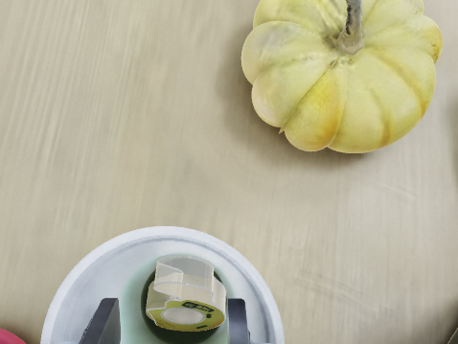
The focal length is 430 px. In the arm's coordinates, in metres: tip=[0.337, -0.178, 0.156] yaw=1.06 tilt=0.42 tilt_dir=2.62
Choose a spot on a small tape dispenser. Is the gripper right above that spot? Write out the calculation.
Small tape dispenser: at (193, 296)
Spot straight below the gripper: (185, 296)
Error right in the image: about 0.005 m
Error up in the image: about -0.001 m
Image right, in the arm's axes = (cos(yaw), sin(yaw)) = (cos(1.06), sin(1.06)) = (0.489, 0.872)
Image up, in the arm's axes = (-sin(yaw), cos(yaw)) = (-0.872, 0.489)
Move = error right * image right + error up * image up = 0.005 * (0.489, 0.872) + (-0.001) * (-0.872, 0.489) = (0.003, 0.004) m
New position = tip + move = (0.337, -0.178) + (0.003, 0.004) = (0.340, -0.174) m
Length of the move = sqrt(0.003^2 + 0.004^2) = 0.005 m
Lined up (within 0.02 m)? 0.005 < 0.02, so yes
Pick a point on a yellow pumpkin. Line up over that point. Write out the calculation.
Yellow pumpkin: at (319, 64)
Spot straight below the gripper: (185, 296)
Error right in the image: about 0.086 m
Error up in the image: about 0.147 m
Image right, in the arm's axes = (cos(yaw), sin(yaw)) = (cos(1.06), sin(1.06)) = (0.489, 0.872)
Image up, in the arm's axes = (-sin(yaw), cos(yaw)) = (-0.872, 0.489)
Move = error right * image right + error up * image up = 0.086 * (0.489, 0.872) + 0.147 * (-0.872, 0.489) = (-0.086, 0.147) m
New position = tip + move = (0.337, -0.178) + (-0.086, 0.147) = (0.251, -0.031) m
Length of the move = sqrt((-0.086)^2 + 0.147^2) = 0.170 m
Lined up before the move (within 0.02 m)? 0.170 >= 0.02, so no
